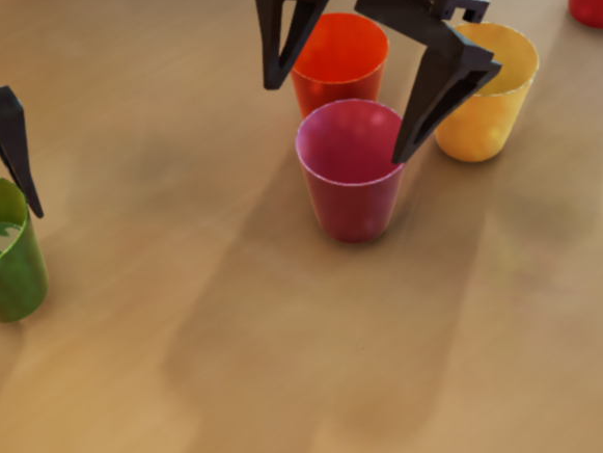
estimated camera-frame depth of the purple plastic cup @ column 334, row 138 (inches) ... 23.2
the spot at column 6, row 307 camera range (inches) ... 21.1
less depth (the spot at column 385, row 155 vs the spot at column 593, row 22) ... spot at column 385, row 155
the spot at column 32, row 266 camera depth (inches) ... 20.9
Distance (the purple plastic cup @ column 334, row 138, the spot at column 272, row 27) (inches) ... 4.4
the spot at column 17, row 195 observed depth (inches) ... 20.8
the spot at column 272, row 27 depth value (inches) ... 19.8
